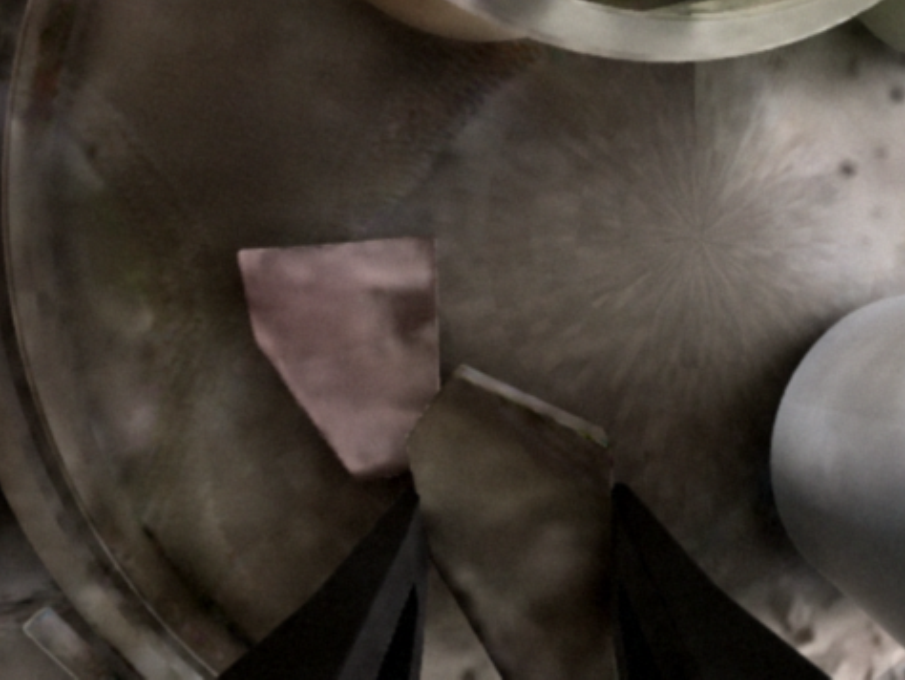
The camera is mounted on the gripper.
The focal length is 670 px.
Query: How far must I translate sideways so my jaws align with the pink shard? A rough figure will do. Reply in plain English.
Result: Should be 3 cm left.
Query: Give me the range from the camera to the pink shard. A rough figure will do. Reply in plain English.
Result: About 13 cm from the camera.
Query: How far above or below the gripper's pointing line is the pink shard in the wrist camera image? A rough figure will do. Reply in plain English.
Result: 1 cm up in the tool frame.
